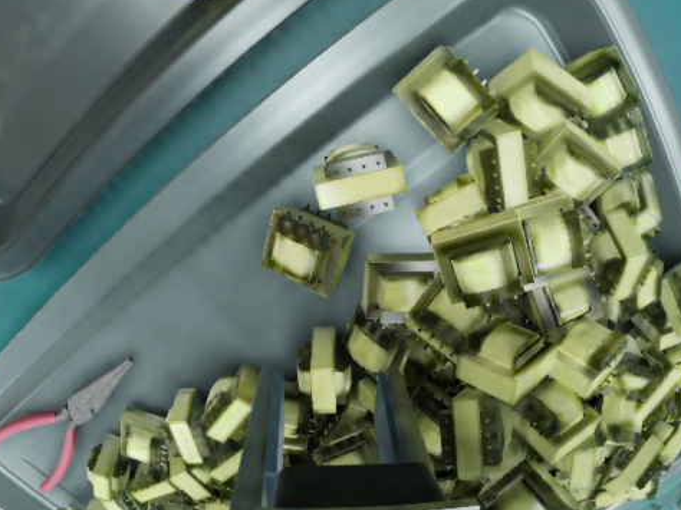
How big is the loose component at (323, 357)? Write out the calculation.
Actual span ≈ 3.1 cm
Opposite edges: (323, 327), (323, 413)
Apparent span = 413 - 327 = 86 px
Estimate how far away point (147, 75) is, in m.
0.127
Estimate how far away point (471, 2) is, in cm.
11.7
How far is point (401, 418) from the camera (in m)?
0.124
